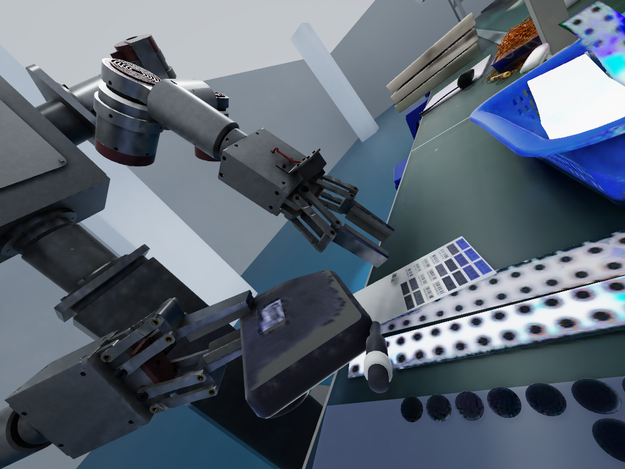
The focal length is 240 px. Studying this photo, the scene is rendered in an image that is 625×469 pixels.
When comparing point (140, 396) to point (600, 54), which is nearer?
point (140, 396)

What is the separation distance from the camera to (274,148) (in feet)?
0.919

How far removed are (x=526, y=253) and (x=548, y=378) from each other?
114mm

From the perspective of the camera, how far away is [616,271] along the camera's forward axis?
0.538 feet

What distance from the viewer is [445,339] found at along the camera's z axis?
0.207m

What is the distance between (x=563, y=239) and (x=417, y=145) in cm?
59.7

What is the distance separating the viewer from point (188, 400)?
219 mm

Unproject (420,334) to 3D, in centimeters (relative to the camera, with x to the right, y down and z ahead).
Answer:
(10.1, 9.4, 22.7)

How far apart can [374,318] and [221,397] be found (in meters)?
0.423

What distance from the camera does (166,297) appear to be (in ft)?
1.650

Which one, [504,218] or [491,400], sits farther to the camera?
[504,218]

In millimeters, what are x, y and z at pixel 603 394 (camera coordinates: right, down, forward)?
(153, 84, 127)

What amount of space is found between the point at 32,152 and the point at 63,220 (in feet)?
0.417

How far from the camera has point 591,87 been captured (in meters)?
0.280

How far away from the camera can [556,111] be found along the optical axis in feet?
0.970

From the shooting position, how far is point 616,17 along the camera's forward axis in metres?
0.267

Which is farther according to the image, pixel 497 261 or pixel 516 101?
pixel 516 101
